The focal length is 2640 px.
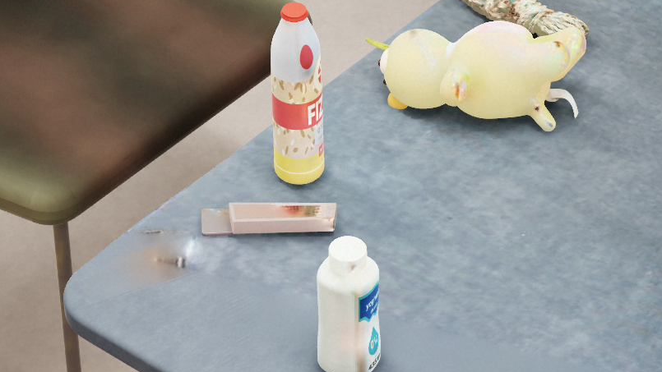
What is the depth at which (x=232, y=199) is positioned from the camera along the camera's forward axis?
9.685ft

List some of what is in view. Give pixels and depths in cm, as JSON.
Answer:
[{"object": "yellow plush toy", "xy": [523, 65], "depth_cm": 297.6}]

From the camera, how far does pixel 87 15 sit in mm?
3842

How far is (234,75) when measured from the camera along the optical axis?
3.748 meters

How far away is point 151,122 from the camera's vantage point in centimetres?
366.2

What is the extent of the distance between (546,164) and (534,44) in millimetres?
137

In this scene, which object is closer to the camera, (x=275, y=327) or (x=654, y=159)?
(x=275, y=327)

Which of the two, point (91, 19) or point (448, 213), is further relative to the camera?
point (91, 19)

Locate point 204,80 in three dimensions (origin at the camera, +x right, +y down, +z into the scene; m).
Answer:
(-0.179, -0.149, 3.728)

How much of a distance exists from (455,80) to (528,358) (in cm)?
37.8

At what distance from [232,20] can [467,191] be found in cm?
95.2

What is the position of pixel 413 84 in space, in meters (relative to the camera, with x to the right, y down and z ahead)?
(0.094, -0.116, 3.026)

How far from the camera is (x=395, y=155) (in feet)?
9.863

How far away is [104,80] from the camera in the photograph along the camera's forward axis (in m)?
3.731

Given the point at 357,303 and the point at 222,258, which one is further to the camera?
the point at 222,258

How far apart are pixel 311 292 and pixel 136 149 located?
0.848 m

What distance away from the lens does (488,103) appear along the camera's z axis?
9.850 feet

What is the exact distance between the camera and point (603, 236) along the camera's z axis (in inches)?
114.28
